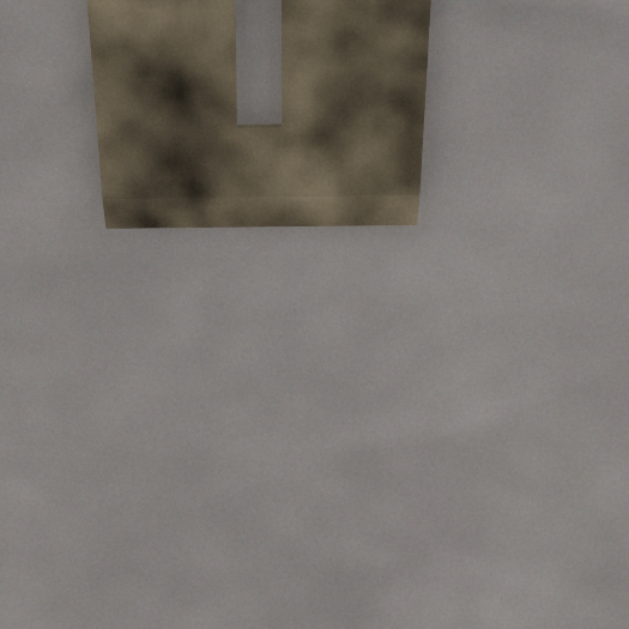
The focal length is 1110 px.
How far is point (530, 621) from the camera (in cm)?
18.9
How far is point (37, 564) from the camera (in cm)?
18.7
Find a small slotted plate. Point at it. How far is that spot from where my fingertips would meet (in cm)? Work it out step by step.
Where the fingertips would meet: pixel (266, 203), depth ≈ 9.7 cm
Small slotted plate: pixel (213, 177), depth ≈ 15.3 cm
Forward = object depth - fingertip depth = 15.3 - 9.7 = 5.6 cm
Right of the fingertips ≈ -0.5 cm
Down from the fingertips ≈ -0.8 cm
Total distance = sqrt(forward^2 + right^2 + down^2) = sqrt(5.6^2 + (-0.5)^2 + (-0.8)^2) = 5.7 cm
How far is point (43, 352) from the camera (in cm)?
16.9
